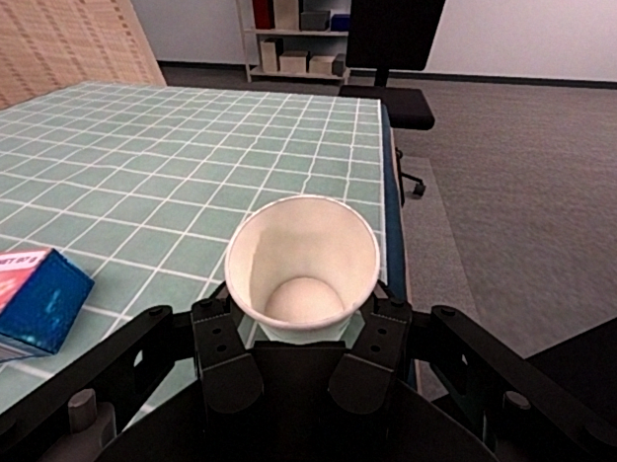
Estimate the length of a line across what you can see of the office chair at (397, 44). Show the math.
Physical size: about 42.4 cm
Edge pixels: (347, 38), (430, 49)
Apparent size = sqrt((430 - 347)^2 + (49 - 38)^2) = 84 px
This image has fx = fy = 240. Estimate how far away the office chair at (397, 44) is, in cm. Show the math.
Depth = focal length * physical size / apparent size = 240 * 42.4 / 84 = 121.1 cm
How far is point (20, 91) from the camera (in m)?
0.606
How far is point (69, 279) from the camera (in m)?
0.166
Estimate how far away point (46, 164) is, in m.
0.314
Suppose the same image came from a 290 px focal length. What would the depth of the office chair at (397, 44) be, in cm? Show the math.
Depth = focal length * physical size / apparent size = 290 * 42.4 / 84 = 146.4 cm
